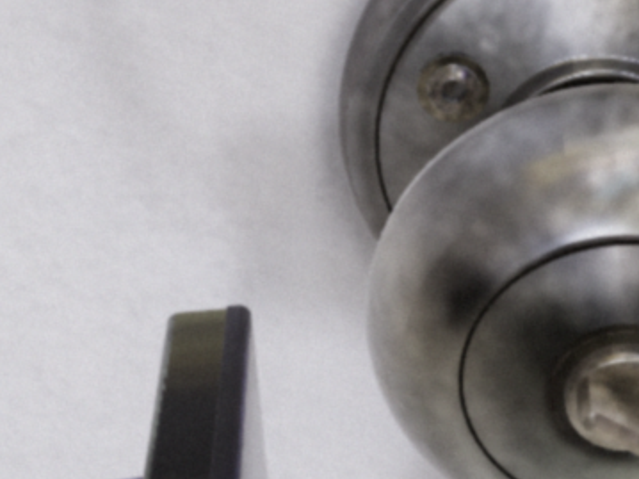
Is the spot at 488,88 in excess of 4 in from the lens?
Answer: Yes.
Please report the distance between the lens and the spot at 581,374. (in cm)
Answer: About 16.2 cm.
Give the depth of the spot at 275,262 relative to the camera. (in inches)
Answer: About 9.2 in.
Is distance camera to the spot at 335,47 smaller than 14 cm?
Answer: No.
